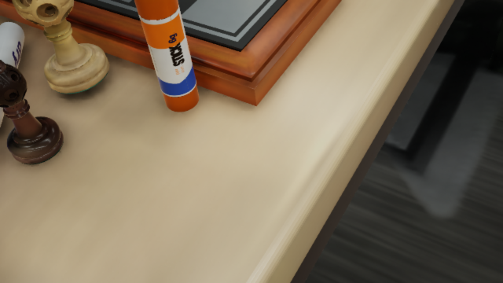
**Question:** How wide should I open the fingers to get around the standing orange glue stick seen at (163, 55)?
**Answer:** Maybe 0.8 inches.

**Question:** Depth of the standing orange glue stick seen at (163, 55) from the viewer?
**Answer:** Approximately 10.5 inches.

